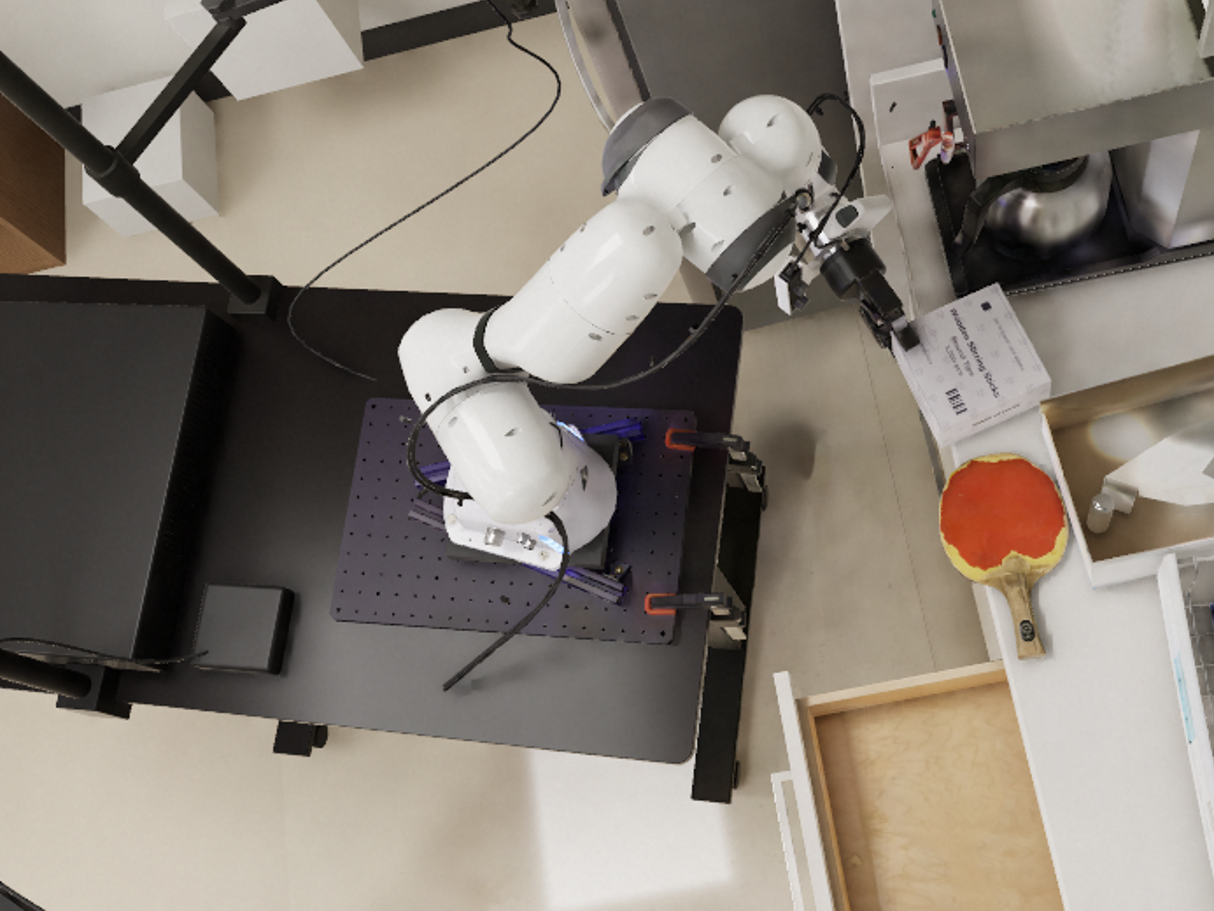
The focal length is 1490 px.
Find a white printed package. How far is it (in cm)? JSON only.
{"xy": [981, 363], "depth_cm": 182.1}
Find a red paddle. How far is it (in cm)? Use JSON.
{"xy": [1011, 552], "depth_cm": 179.0}
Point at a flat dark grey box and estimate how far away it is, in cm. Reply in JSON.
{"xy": [230, 633], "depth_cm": 192.4}
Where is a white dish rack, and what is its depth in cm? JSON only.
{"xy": [1202, 785], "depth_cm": 159.2}
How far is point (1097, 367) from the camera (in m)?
1.86
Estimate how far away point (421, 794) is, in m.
2.72
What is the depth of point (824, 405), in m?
2.82
